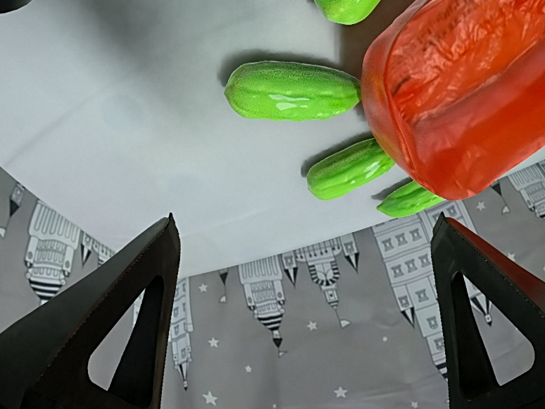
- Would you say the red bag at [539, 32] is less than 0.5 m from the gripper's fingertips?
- yes
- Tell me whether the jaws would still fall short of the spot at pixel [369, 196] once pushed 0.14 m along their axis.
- yes
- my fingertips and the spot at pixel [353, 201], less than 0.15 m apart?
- no
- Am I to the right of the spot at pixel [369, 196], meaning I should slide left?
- no
